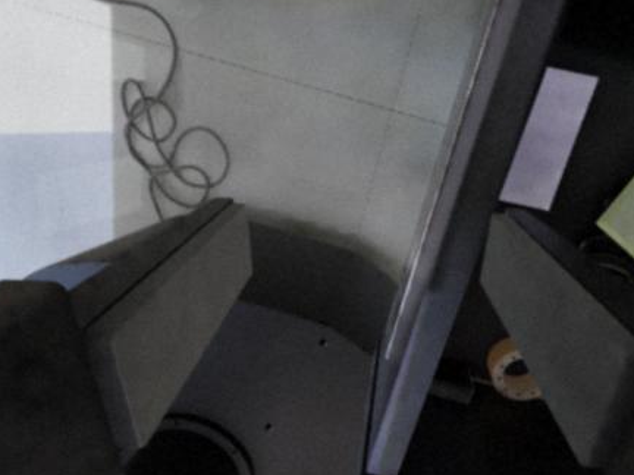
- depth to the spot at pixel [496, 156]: 131mm
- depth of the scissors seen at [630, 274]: 210mm
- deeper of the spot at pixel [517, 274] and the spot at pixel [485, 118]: the spot at pixel [485, 118]
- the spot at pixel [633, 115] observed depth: 201mm
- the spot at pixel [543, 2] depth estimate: 115mm
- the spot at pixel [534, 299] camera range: 57mm
